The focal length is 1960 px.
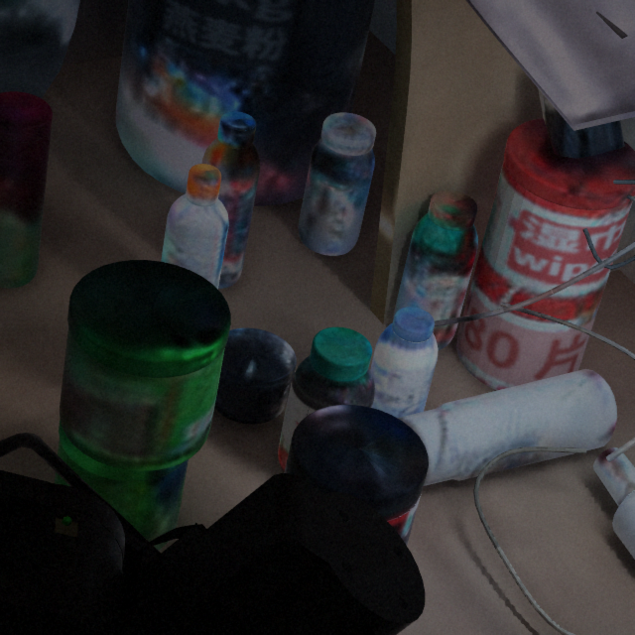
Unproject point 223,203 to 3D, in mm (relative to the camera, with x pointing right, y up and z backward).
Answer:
(-67, 81, -1405)

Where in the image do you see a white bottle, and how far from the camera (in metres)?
[194, 213], 1.343 metres

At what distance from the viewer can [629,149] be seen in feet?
4.47

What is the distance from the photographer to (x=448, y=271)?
139.3 cm

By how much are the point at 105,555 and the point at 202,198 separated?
25.04 inches

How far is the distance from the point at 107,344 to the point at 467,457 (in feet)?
0.98

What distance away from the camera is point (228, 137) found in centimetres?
138.1

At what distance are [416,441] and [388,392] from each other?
0.541ft

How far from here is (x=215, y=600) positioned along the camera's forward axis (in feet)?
2.31

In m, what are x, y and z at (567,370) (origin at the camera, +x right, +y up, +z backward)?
(0.180, -0.038, -1.415)

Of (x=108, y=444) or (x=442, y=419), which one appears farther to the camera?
(x=442, y=419)

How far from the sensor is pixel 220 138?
1.39 metres

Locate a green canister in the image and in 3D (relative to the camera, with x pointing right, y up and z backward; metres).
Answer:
[131,364], at (-0.105, -0.027, -1.110)

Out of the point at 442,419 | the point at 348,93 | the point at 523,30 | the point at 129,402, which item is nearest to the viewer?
the point at 523,30

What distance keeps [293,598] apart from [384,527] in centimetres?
5.4

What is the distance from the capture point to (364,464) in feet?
3.73

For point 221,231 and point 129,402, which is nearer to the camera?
point 129,402

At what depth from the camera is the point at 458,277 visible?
140.0 cm

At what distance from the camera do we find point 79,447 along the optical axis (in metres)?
1.17
